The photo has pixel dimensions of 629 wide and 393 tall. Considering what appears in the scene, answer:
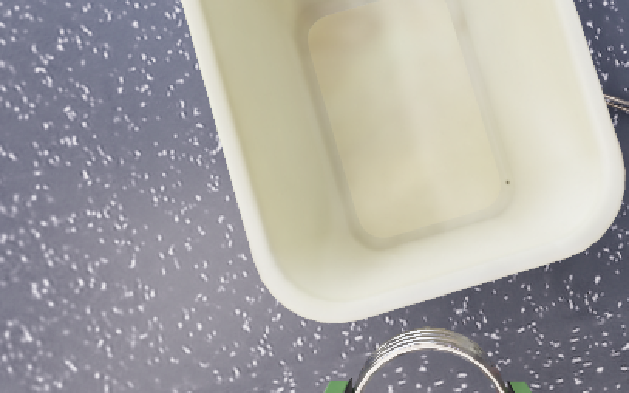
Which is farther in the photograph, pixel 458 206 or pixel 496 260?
pixel 458 206

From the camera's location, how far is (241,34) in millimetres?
264

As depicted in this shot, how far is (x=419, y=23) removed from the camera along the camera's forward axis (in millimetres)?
340

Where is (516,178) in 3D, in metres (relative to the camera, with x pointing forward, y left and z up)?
(0.293, -0.170, 0.016)

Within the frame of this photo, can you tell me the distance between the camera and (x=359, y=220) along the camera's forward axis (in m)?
0.345

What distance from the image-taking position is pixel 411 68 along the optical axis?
339 millimetres

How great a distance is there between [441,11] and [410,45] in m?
0.043

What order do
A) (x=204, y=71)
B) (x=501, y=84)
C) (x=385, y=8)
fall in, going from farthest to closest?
(x=385, y=8) > (x=501, y=84) > (x=204, y=71)

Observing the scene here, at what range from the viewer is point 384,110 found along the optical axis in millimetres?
345

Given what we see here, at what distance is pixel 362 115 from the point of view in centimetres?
35.0

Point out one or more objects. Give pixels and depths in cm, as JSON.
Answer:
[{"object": "cream plastic box", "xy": [467, 161], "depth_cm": 32.0}]

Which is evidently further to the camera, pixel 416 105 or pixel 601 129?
pixel 416 105

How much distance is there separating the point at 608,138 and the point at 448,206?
16.7cm

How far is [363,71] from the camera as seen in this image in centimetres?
35.2

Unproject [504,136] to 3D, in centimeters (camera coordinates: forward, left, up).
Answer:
(29.8, -16.0, 5.2)

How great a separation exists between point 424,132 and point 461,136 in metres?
0.034

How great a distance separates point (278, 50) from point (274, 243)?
0.568 feet

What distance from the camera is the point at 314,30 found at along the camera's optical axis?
36.7 cm
